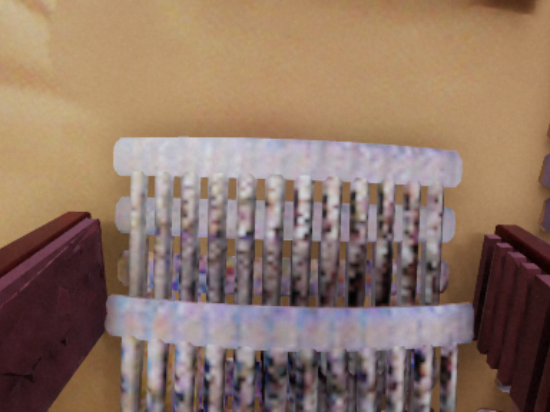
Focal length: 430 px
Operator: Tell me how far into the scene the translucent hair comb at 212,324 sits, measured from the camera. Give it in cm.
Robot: I'd estimate 7.2 cm.
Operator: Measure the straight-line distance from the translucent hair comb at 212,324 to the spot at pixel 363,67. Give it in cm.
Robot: The distance is about 5.4 cm.
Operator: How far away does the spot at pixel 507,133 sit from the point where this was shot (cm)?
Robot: 8.4 cm from the camera.
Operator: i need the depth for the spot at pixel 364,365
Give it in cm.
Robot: Somewhere near 7.2 cm.
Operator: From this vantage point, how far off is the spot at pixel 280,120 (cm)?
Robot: Maybe 8.5 cm.
